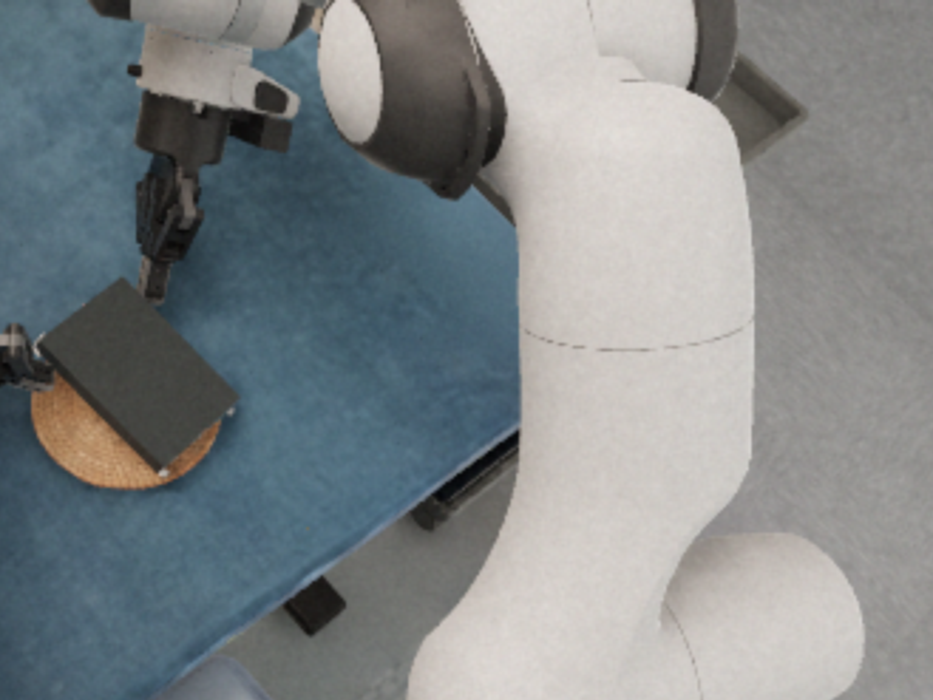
Q: how long is the flat box located at [151, 409]
A: approximately 144 millimeters
